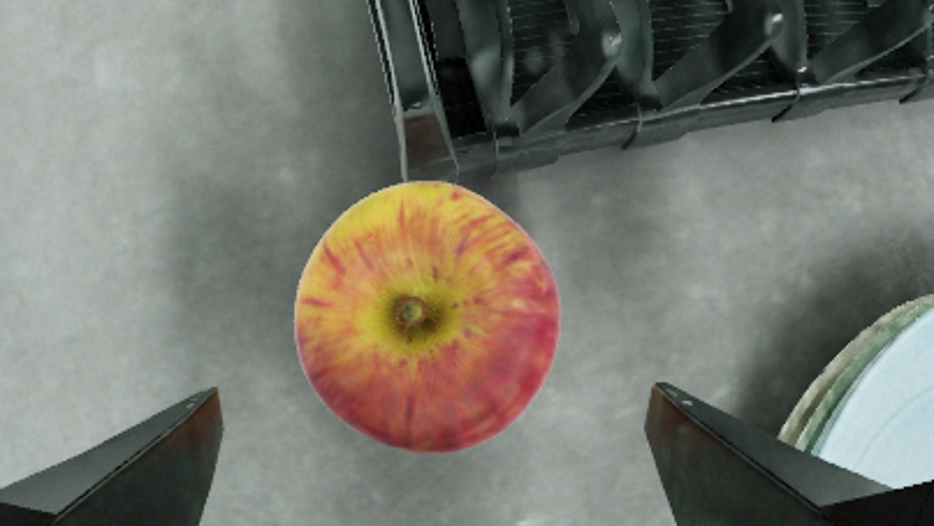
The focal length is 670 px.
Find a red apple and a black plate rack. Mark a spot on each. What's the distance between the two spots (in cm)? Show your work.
Red apple: pixel (469, 323), depth ≈ 15.3 cm
Black plate rack: pixel (534, 45), depth ≈ 21.5 cm
Gap across the image ≈ 9.4 cm
Depth gap = 21.5 - 15.3 = 6.2 cm
Distance = sqrt(gap across the image^2 + depth gap^2) = sqrt(9.4^2 + 6.2^2) = 11.3 cm
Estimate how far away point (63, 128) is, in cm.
21.9
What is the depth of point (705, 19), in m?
0.22
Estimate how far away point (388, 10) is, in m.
0.14
